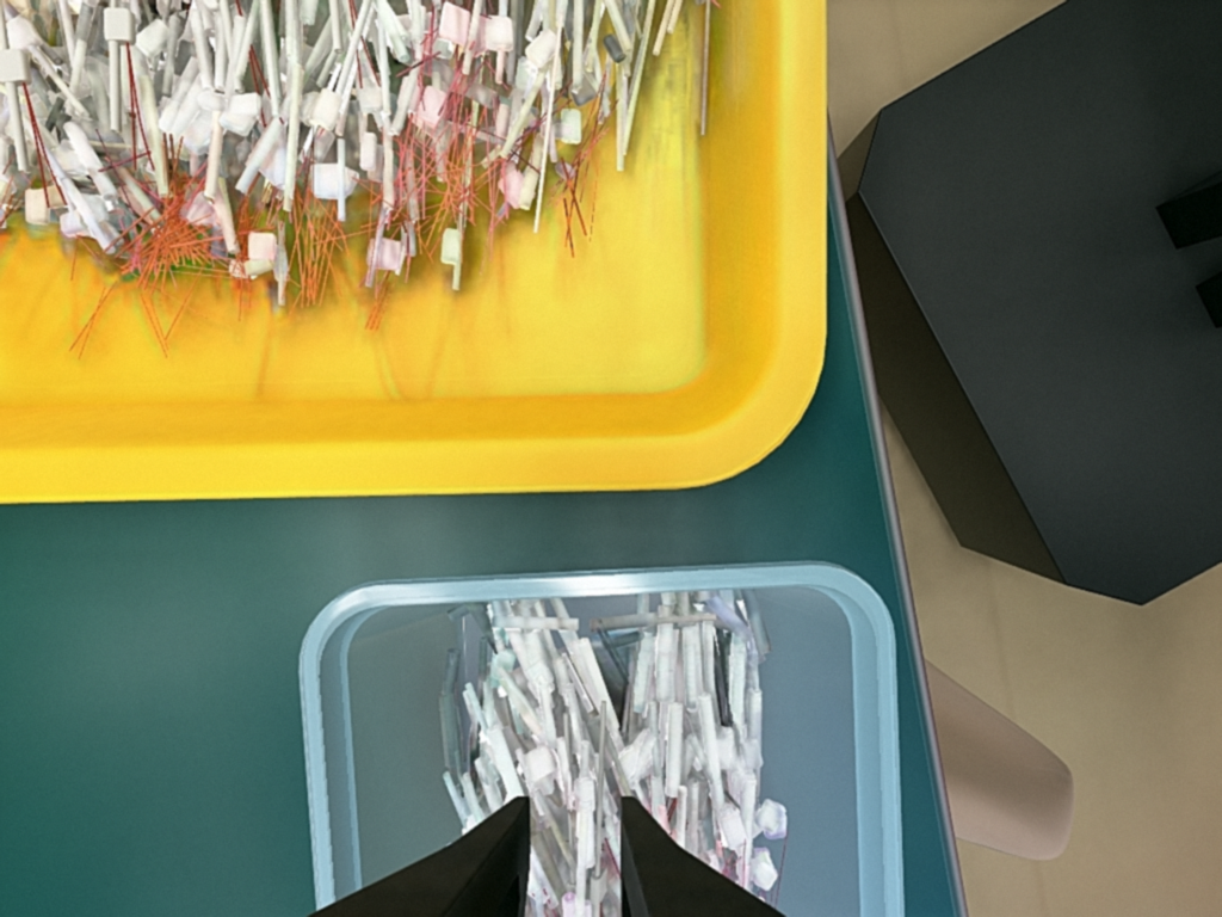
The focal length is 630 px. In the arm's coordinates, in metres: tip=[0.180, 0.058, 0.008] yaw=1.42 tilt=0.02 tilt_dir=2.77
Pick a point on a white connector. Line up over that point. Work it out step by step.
White connector: at (599, 892)
Spot straight below the gripper: (584, 712)
Error right in the image ≈ 0.003 m
Error up in the image ≈ -0.041 m
Image right, in the arm's axes = (cos(yaw), sin(yaw)) = (cos(1.42), sin(1.42)) = (0.150, 0.989)
Image up, in the arm's axes = (-sin(yaw), cos(yaw)) = (-0.989, 0.150)
Move = error right * image right + error up * image up = 0.003 * (0.150, 0.989) + (-0.041) * (-0.989, 0.150) = (0.041, -0.003) m
Goal = tip + move = (0.180, 0.058) + (0.041, -0.003) = (0.221, 0.055) m
Distance to move = sqrt(0.041^2 + (-0.003)^2) = 0.041 m
Lined up to begin with (within 0.02 m)? 0.041 >= 0.02, so no
